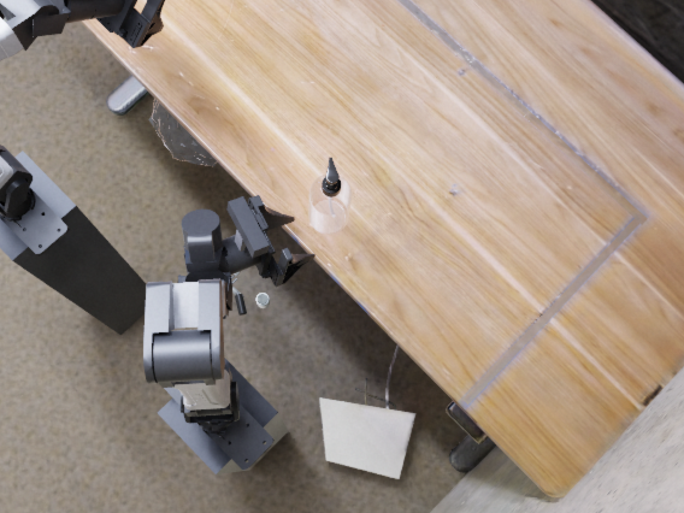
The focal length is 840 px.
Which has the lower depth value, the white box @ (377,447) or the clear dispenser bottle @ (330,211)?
the clear dispenser bottle
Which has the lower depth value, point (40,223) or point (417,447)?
point (40,223)
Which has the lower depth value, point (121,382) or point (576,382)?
point (576,382)
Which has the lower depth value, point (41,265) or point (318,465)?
point (41,265)
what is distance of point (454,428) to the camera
2.26 m
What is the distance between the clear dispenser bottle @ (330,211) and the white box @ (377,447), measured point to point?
0.99 m
